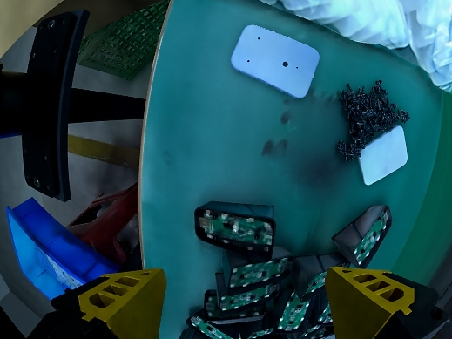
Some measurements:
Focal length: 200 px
Query: Quick check: fingertips to the white plastic cover at column 259, row 55, along the approach axis, how far?
Options: 13 centimeters | 4 centimeters | 7 centimeters | 22 centimeters
Result: 7 centimeters
Query: Quick check: fingertips to the small white cover at column 373, row 159, along the approach axis, how far?
Options: 13 centimeters | 8 centimeters | 5 centimeters
Result: 8 centimeters
Query: Quick check: fingertips to the spot at pixel column 441, row 185, along the approach axis, how far?
Options: 15 centimeters | 23 centimeters | 10 centimeters | 36 centimeters
Result: 10 centimeters
Query: Quick check: fingertips to the spot at pixel column 177, row 129, along the approach axis, how far?
Options: 30 centimeters | 59 centimeters | 8 centimeters | 15 centimeters
Result: 8 centimeters
Query: lateral offset of the spot at pixel column 177, row 129 from the gripper fingers?
Options: 6 centimeters left | 6 centimeters right
Result: 6 centimeters left
Query: State whether the spot at pixel column 441, row 185 appears left or right of the gripper.
Options: left | right
Result: right
